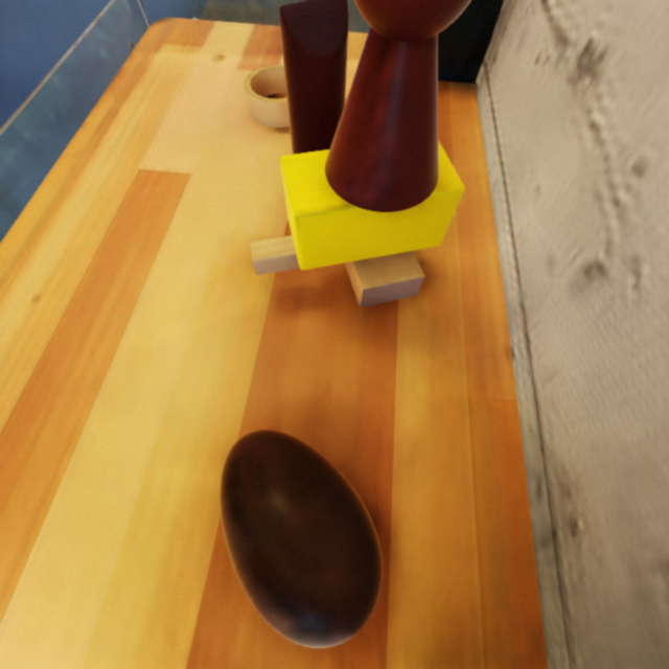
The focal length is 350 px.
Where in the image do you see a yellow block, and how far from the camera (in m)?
(332, 238), 0.125 m

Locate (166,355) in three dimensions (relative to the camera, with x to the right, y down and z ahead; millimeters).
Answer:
(-71, 9, 149)

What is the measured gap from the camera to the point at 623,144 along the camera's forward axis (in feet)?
0.327

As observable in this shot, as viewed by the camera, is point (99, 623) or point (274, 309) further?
point (274, 309)

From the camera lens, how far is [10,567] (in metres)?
0.115

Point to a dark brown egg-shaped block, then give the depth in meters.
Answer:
[295, 507], 0.089 meters

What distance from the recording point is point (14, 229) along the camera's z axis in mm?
178

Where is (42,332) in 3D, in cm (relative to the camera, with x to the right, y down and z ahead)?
(-12.7, -0.1, 15.3)

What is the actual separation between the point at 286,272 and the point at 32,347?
113 mm

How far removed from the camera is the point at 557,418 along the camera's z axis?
0.116 m

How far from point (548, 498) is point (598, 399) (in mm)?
40

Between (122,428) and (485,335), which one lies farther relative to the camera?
(485,335)

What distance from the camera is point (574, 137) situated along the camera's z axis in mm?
123

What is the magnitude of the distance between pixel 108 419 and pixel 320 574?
0.339 feet

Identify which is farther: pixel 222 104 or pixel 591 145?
pixel 222 104

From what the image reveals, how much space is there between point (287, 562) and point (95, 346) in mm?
124

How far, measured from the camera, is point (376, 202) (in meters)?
0.109

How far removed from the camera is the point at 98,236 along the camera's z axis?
17.7cm

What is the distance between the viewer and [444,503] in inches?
4.96

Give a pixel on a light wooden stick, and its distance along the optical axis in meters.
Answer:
[280, 252], 0.142 meters
